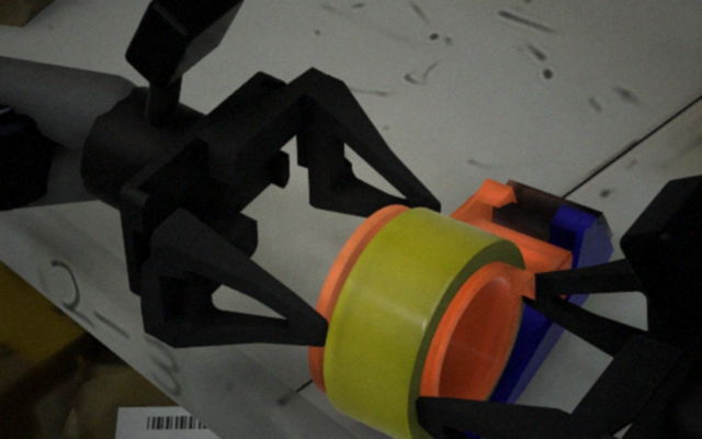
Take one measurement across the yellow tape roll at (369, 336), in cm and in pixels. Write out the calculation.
Real size ≈ 9.4 cm
Edges: (356, 420), (463, 222)
Size in pixels = √((463 - 356)² + (420 - 222)²) = 225 px
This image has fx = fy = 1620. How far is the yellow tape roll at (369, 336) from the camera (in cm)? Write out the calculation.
Depth = focal length × real size / size in pixels = 1620 × 9.4 / 225 = 67.7 cm
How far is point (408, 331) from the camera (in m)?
0.643
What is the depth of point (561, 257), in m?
0.728
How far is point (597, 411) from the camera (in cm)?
60.0
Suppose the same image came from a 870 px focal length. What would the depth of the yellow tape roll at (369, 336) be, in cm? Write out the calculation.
Depth = focal length × real size / size in pixels = 870 × 9.4 / 225 = 36.3 cm
